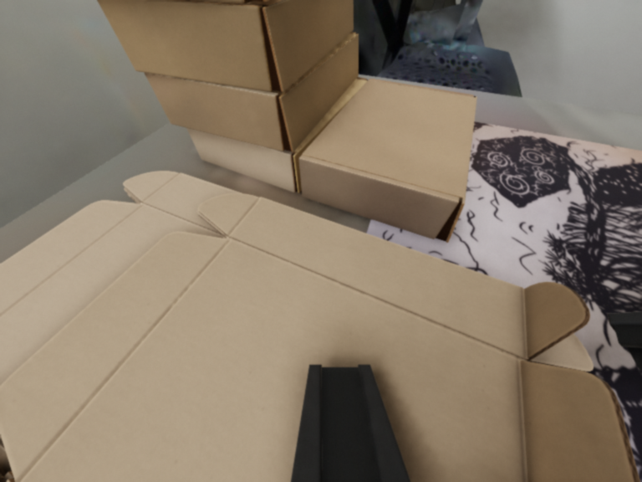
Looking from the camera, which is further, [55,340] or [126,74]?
[126,74]

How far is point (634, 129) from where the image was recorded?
0.29 m

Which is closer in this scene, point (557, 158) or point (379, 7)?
point (557, 158)

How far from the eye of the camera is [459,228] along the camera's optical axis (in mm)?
188

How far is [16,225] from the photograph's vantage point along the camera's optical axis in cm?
19.3

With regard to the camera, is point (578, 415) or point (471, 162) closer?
point (578, 415)

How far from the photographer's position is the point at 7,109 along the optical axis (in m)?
0.36

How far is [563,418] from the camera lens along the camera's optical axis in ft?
0.26

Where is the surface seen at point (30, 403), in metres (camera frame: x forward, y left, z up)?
(0.094, 0.121, -0.068)

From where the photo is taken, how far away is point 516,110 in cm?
32.4

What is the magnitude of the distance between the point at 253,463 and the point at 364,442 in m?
0.05

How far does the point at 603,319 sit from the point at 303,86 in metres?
0.26

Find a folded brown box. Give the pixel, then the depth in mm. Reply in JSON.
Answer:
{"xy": [361, 160], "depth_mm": 175}

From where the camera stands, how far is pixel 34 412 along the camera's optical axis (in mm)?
92

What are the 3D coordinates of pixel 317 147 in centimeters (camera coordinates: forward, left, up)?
(18.6, 0.3, 7.7)

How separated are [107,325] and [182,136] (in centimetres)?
24.7

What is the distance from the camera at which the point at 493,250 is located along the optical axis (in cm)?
17.5

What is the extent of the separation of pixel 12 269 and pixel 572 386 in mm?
286
